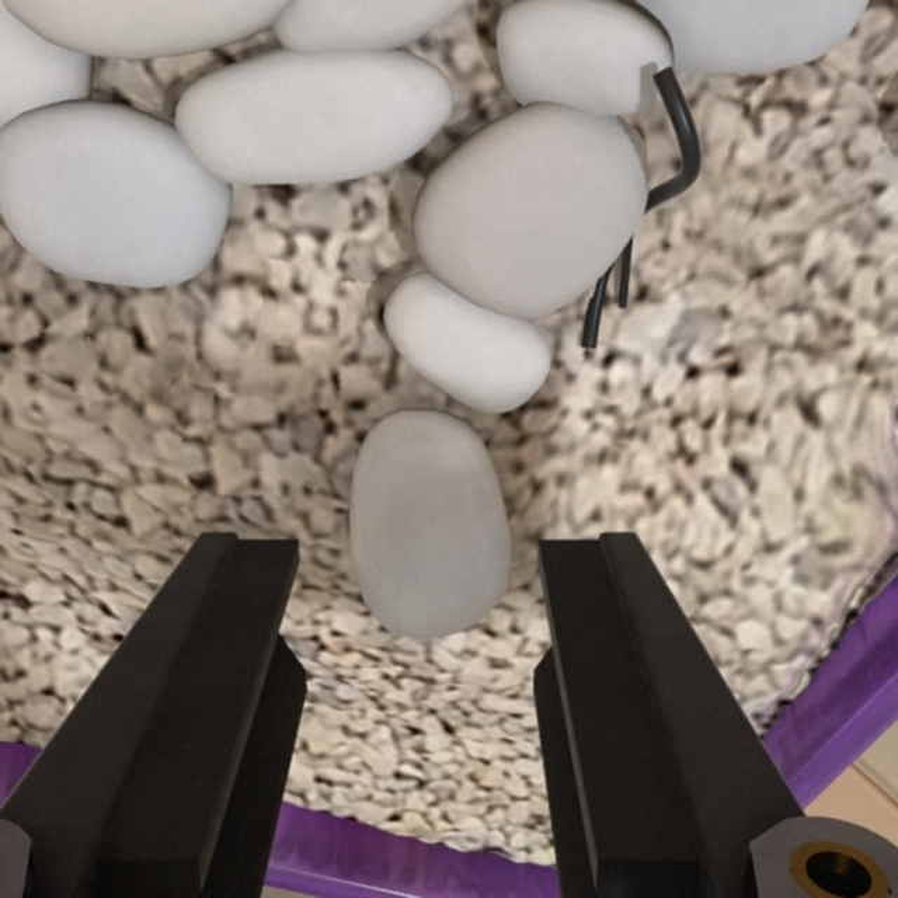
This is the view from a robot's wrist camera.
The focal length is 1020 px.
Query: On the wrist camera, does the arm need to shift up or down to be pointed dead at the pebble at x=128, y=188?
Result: up
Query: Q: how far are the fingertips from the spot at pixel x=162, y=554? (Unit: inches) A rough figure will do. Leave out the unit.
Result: 2
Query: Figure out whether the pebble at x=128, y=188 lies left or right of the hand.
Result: left
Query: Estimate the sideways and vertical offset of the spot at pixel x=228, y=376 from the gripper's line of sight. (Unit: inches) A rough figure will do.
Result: left by 1 / up by 1
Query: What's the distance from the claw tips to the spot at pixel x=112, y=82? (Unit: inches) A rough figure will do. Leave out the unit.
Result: 3
